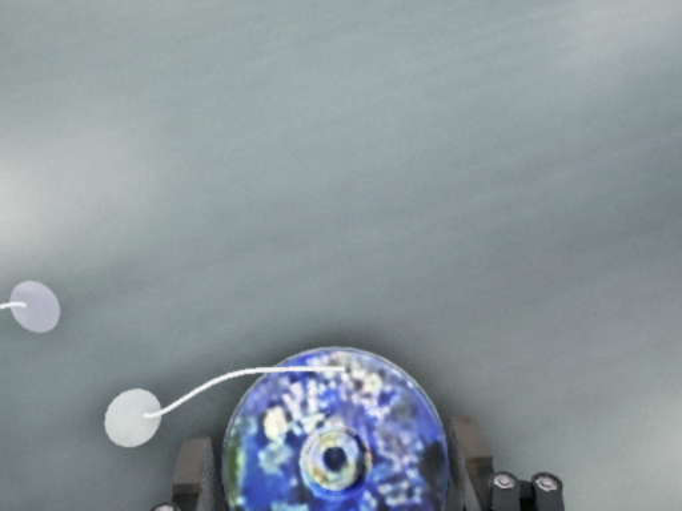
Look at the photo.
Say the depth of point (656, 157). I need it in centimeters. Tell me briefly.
Point (656, 157) sits about 21.4 cm away.

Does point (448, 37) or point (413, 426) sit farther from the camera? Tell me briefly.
That would be point (448, 37).

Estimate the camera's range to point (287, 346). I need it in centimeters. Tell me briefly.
It's roughly 19.0 cm from the lens.

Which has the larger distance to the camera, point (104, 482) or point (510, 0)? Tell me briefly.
Looks like point (510, 0).

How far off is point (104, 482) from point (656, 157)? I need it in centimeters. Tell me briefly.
It's about 22.3 cm.

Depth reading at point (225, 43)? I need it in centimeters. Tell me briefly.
About 22.3 cm from the camera.

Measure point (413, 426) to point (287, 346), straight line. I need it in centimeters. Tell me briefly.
About 5.0 cm apart.

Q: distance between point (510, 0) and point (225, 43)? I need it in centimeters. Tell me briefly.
I'd say 11.7 cm.

